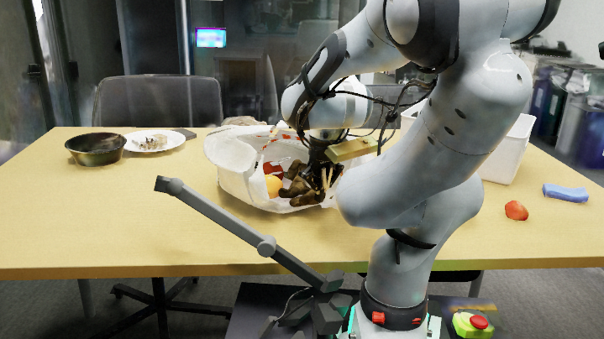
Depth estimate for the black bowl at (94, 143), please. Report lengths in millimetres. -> 1463 millimeters.
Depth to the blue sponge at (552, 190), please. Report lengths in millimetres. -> 1262 millimeters.
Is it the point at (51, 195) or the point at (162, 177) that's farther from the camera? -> The point at (51, 195).
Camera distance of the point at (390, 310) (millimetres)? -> 768 millimeters.
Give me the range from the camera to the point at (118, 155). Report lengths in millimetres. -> 1392 millimeters.
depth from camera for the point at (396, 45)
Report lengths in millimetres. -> 520 millimeters.
